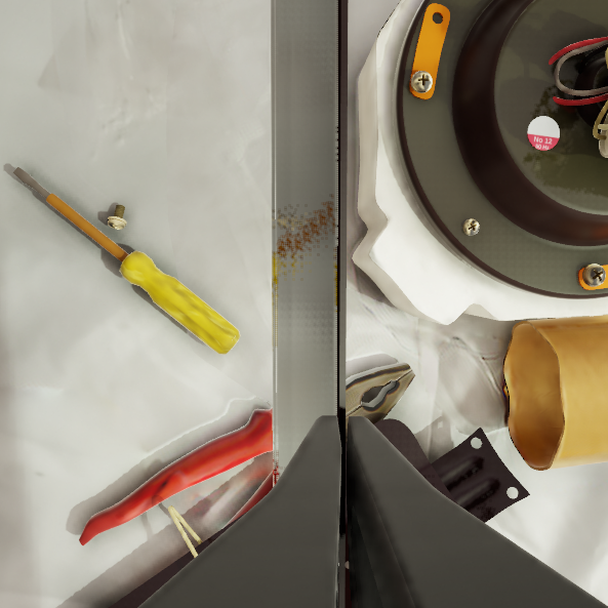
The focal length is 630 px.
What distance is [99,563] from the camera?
14.03 inches

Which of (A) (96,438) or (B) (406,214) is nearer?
(B) (406,214)

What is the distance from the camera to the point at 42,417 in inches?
13.87

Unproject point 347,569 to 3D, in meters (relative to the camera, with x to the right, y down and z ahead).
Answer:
(0.024, 0.145, 0.344)

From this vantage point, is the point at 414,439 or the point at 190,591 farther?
the point at 414,439

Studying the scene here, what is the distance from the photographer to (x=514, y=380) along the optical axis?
14.88 inches

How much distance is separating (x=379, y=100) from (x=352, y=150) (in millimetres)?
58

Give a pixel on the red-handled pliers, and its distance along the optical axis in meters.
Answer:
[219,448], 0.346 meters

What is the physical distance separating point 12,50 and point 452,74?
0.234 m

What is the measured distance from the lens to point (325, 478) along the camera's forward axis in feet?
0.239

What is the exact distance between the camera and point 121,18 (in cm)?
35.1

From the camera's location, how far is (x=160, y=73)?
354 mm

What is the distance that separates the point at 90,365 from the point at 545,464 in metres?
0.257

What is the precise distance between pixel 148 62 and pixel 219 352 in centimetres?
16.5

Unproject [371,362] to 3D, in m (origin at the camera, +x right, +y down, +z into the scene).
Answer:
(0.040, 0.034, 0.370)

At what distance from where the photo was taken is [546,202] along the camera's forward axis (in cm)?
29.2

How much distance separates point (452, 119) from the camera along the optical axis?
30.3cm

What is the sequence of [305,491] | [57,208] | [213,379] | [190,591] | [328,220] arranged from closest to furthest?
[190,591], [305,491], [328,220], [57,208], [213,379]

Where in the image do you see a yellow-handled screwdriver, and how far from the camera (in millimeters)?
[137, 273], 338 millimeters
